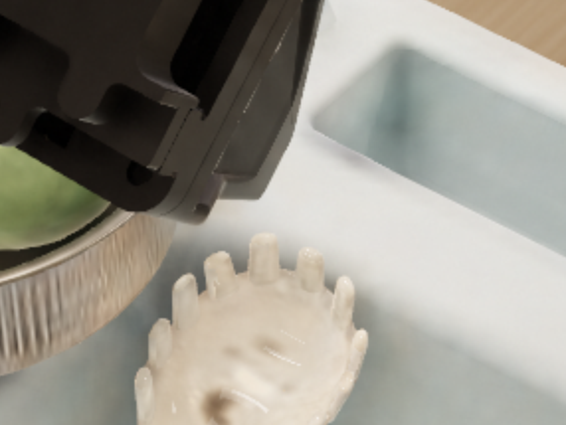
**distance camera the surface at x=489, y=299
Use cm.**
58.4 centimetres

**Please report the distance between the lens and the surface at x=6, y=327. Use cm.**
55.1 centimetres

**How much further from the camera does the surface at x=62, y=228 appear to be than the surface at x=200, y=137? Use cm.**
15.8 centimetres

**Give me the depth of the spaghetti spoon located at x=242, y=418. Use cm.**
59.0 centimetres

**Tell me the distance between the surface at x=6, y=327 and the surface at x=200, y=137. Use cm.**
15.5 centimetres

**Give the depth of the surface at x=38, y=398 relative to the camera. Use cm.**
58.3 centimetres

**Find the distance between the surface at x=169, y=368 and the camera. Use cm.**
59.0 centimetres

